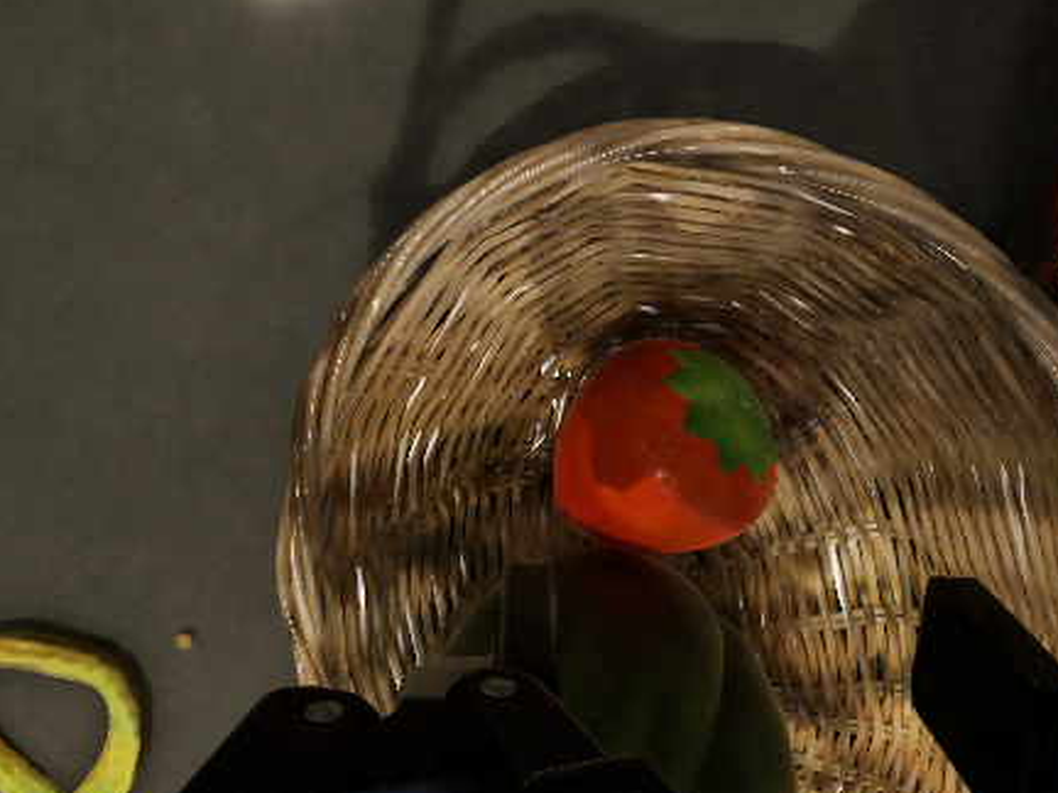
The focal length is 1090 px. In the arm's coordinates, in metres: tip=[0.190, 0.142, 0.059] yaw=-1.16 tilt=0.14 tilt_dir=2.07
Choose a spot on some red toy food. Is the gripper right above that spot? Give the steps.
Red toy food: at (672, 461)
Spot straight below the gripper: (720, 514)
Offset right in the picture ≈ -0.010 m
Offset up in the picture ≈ 0.012 m
Picture right, in the arm's axes = (cos(yaw), sin(yaw)) = (cos(-1.16), sin(-1.16)) = (0.399, -0.917)
Picture up, in the arm's axes = (-sin(yaw), cos(yaw)) = (0.917, 0.399)
Move = offset right × picture right + offset up × picture up = -0.010 × (0.399, -0.917) + 0.012 × (0.917, 0.399) = (0.007, 0.014) m
New position = tip + move = (0.190, 0.142) + (0.007, 0.014) = (0.197, 0.156) m
Length of the move = √(0.007² + 0.014²) = 0.016 m
Lined up (within 0.02 m)? 0.016 < 0.02, so yes
